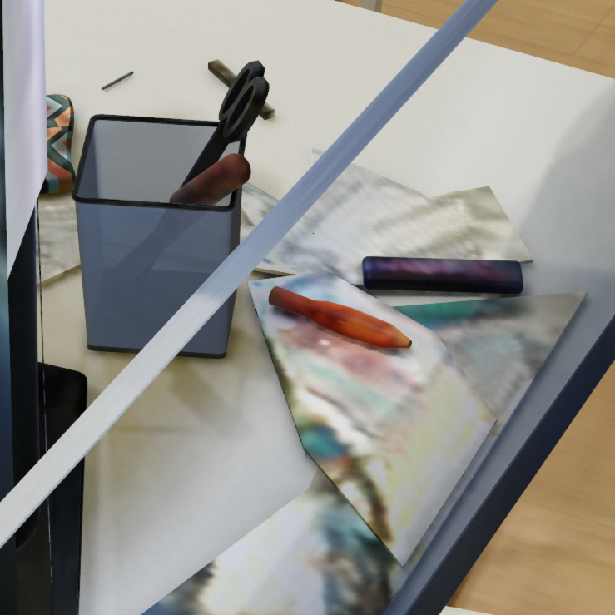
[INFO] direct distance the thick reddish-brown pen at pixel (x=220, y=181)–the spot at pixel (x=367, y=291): 14 centimeters.
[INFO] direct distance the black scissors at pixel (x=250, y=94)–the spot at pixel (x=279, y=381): 14 centimeters.
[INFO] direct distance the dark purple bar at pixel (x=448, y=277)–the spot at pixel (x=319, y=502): 19 centimeters.
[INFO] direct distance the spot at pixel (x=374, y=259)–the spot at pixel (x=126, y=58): 25 centimeters.
